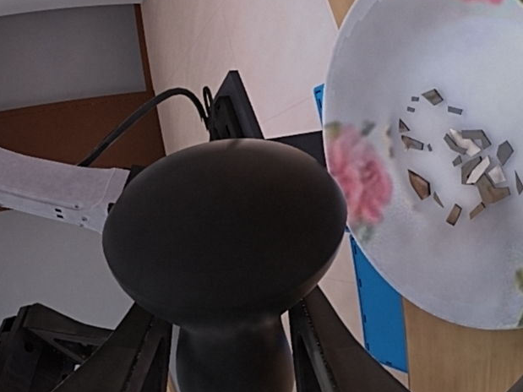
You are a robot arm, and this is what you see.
the white floral bowl at pixel x=465, y=168 lateral offset from the fingertips: right: 13 cm
the white floral bowl at pixel x=465, y=168 depth from viewpoint: 17 cm
